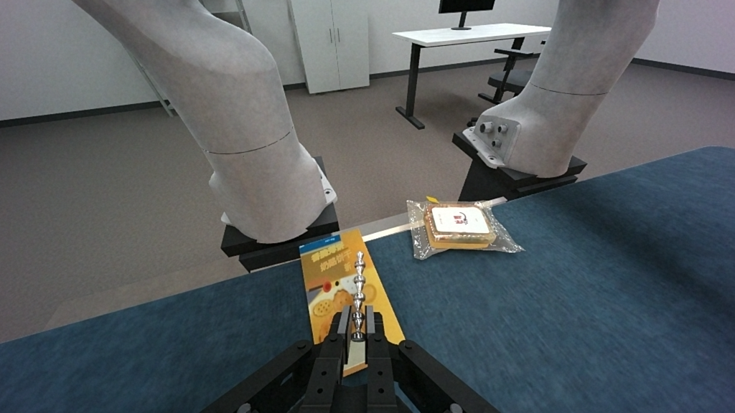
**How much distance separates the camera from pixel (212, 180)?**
286mm

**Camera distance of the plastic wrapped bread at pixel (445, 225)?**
310mm

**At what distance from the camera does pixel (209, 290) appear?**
286mm

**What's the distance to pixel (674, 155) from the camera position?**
471mm

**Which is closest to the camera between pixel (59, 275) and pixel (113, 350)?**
pixel (113, 350)

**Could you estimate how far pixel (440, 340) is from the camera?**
235mm

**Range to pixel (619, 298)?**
261mm

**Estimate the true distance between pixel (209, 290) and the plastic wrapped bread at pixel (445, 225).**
334mm

